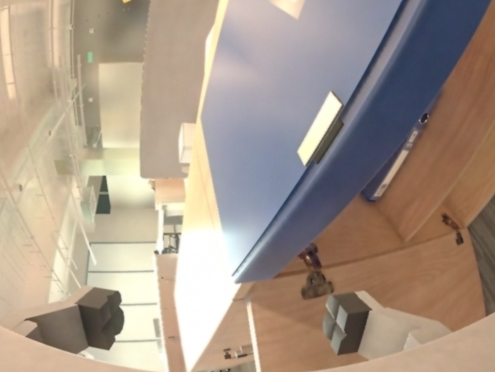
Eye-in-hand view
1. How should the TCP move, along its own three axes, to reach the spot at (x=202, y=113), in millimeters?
33 mm left; 131 mm up; 260 mm forward
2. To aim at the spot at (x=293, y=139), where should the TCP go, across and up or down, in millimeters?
34 mm right; 67 mm up
